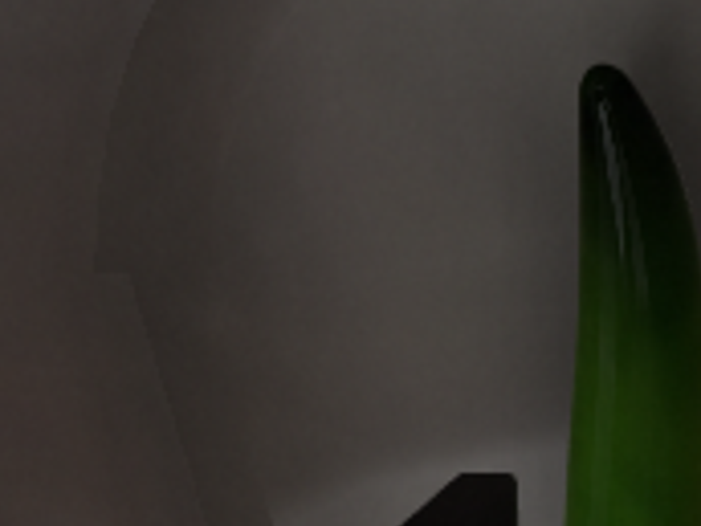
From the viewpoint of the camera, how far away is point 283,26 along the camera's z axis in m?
0.123

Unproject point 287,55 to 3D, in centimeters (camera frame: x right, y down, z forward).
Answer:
(-0.5, -1.6, 12.4)

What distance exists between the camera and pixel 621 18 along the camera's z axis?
0.397ft

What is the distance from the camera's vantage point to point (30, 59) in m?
0.111

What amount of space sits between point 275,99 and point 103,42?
0.015 m

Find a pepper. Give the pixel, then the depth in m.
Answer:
(625, 218), 0.114 m

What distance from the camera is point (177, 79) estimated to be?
12.4cm

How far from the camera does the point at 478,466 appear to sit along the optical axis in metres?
0.136

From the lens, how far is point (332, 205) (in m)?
0.128

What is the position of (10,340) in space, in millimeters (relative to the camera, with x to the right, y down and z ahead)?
(-25, 6, 119)

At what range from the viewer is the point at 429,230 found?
12.9cm

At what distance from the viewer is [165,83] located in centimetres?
12.4
